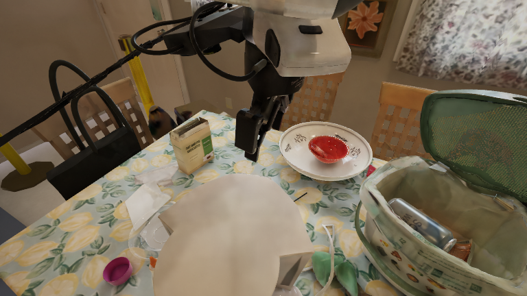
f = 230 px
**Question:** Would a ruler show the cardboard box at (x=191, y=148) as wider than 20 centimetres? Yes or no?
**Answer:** No.

